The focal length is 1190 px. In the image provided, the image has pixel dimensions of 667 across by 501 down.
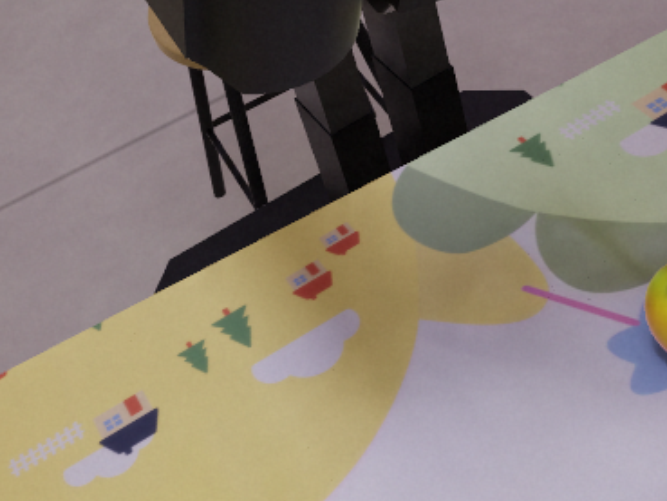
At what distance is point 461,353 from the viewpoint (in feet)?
2.556

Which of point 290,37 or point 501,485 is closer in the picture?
point 290,37

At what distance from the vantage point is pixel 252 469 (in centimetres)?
75.8

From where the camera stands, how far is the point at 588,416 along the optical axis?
72.5 centimetres

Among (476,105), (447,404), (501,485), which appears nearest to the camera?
(501,485)

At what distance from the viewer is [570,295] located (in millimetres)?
789

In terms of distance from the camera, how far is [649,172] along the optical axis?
2.772ft

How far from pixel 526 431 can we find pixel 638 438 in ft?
0.214

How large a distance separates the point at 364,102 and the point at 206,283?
0.350 meters

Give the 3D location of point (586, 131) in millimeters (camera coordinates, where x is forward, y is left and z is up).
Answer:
(888, -187, 88)

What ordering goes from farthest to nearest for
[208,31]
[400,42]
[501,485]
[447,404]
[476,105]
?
1. [476,105]
2. [400,42]
3. [447,404]
4. [501,485]
5. [208,31]

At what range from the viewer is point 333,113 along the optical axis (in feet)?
3.765

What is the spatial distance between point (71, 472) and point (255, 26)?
1.398ft

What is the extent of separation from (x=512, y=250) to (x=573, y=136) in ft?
0.383

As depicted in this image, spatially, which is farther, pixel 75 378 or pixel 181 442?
pixel 75 378

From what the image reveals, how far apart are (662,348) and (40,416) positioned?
422 millimetres

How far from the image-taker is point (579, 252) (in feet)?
2.664

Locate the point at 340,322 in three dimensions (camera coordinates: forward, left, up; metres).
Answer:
(0.821, -0.005, -0.050)

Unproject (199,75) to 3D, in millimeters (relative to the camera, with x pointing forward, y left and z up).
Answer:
(1834, 208, 273)

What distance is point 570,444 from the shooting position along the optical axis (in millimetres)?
716

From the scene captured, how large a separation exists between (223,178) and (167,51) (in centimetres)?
44.4

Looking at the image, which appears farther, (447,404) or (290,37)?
(447,404)

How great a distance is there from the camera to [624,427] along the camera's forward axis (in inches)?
28.12
